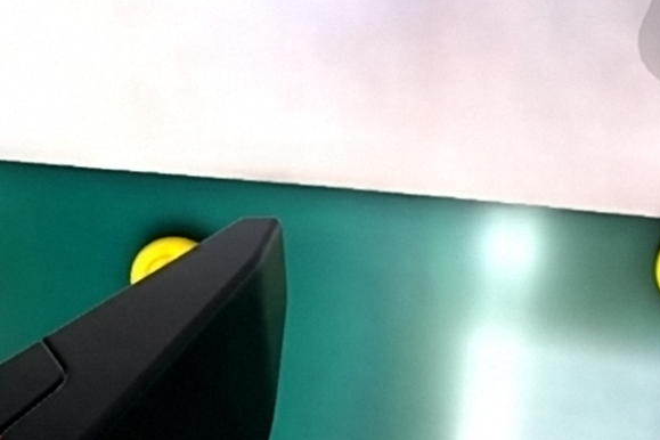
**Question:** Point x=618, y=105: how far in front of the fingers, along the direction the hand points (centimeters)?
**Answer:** It's 8.0 cm.

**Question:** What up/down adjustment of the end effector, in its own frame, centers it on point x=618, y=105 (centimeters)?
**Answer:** Move 1.2 cm down.

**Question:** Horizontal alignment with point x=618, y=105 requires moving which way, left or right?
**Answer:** My answer: right.

